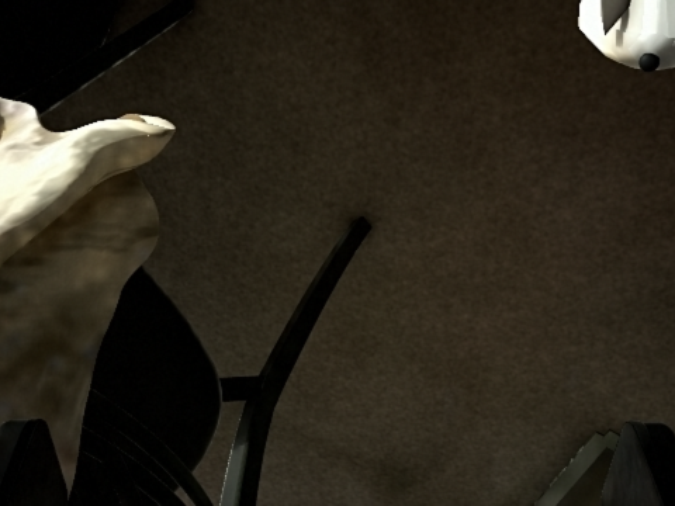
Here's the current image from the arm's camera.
is the surface at 542,311 further away than 3.1 m from cam No.
So how far is the surface at 331,132 from the surface at 234,329? Roughly 0.39 m.
What's the as-the-crow-flies distance from the surface at 490,193 to the surface at 386,48? Roughly 0.25 m.
Tell me the distance from the camera to the surface at 234,329. Roughly 1.34 m.
What is the distance between the camera and the surface at 346,399? Roughly 1.37 m.
